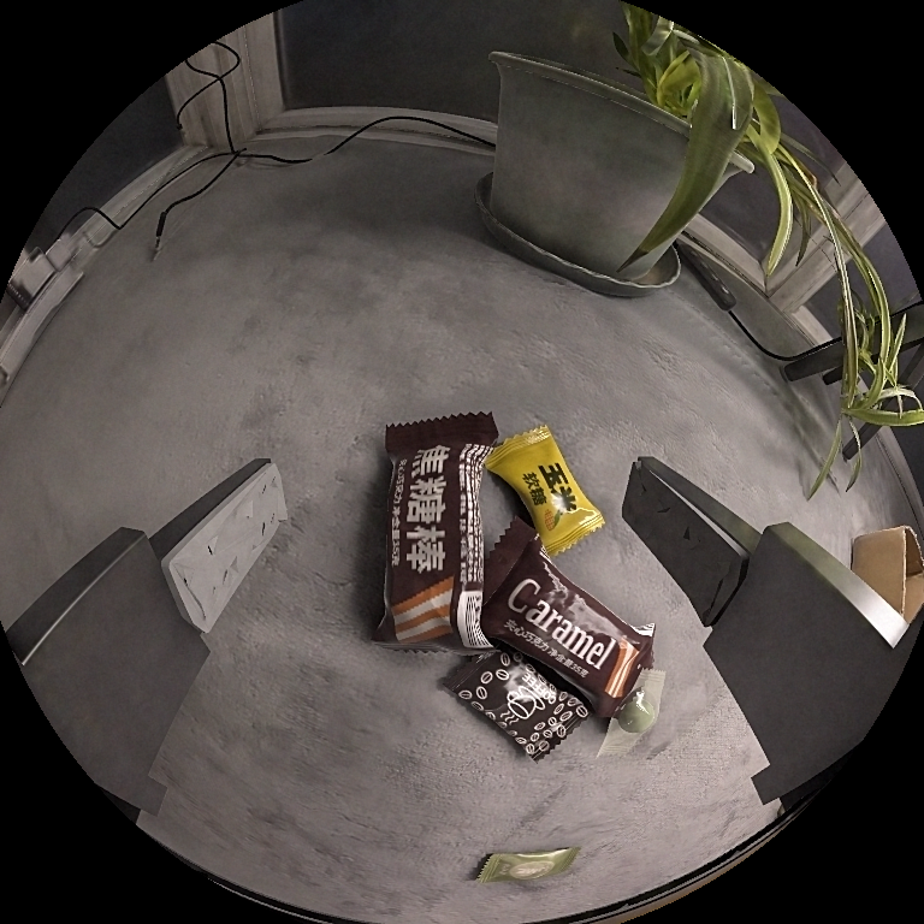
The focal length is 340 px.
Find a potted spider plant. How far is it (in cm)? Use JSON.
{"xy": [587, 149], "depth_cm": 9.7}
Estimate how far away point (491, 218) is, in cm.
16.4
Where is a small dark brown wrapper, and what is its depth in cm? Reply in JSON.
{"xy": [517, 710], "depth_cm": 9.5}
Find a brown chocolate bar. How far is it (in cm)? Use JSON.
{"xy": [436, 542], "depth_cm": 9.5}
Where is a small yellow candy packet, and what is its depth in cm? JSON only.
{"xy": [543, 491], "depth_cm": 12.0}
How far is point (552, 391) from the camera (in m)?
0.147
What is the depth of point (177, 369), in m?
0.130
